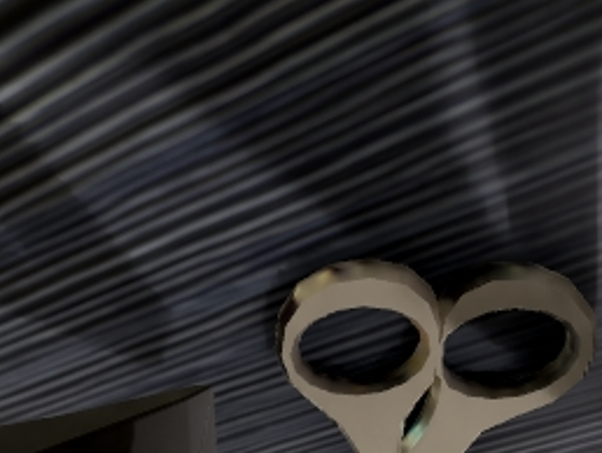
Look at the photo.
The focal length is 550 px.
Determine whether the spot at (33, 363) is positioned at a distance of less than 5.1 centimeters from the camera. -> Nope
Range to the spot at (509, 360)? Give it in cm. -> Roughly 8 centimeters
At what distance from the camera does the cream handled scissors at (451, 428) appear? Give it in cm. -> Roughly 9 centimeters
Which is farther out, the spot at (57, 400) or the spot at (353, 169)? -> The spot at (57, 400)
